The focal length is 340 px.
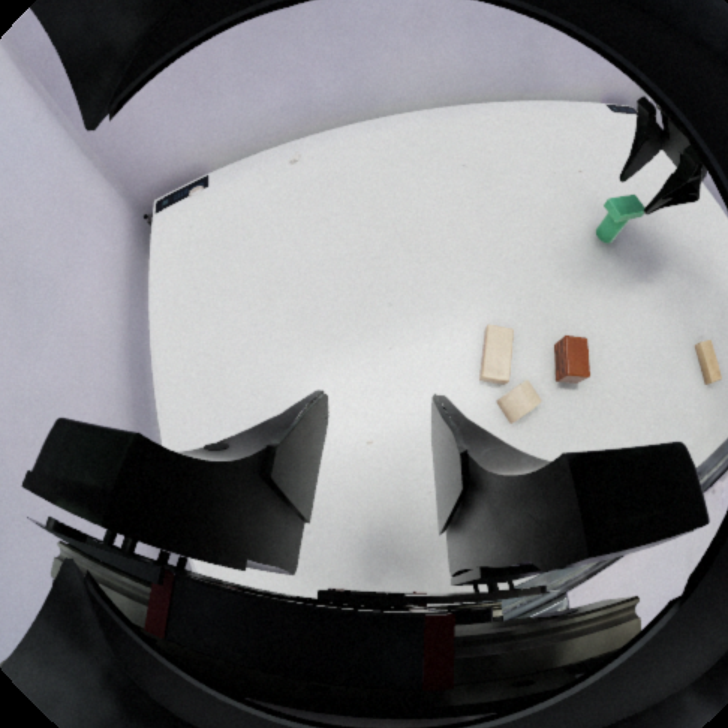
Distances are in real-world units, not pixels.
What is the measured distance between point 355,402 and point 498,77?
2.101 ft

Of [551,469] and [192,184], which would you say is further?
[192,184]

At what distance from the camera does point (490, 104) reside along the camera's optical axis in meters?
0.49

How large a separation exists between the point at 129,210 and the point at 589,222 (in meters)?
0.76

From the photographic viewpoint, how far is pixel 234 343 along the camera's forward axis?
39.4cm

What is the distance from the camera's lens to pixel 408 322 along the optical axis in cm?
37.8

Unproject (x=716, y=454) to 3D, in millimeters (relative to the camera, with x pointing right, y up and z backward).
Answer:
(507, -139, -288)

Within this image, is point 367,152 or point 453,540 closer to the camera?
point 453,540

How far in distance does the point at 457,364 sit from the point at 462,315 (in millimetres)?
59

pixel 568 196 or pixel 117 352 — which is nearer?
pixel 117 352

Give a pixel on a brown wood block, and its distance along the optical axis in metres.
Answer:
(565, 349), 0.318 metres

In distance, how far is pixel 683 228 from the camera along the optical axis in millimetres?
376

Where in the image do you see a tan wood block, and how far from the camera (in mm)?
(498, 369), 336 mm

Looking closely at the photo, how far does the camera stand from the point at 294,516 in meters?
0.11

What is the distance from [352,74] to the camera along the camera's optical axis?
1.327ft

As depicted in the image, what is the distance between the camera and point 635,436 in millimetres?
309

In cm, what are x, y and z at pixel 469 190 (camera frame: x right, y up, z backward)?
(14.9, 24.6, -42.4)

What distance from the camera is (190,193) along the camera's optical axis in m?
0.49

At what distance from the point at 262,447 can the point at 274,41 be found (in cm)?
54.0
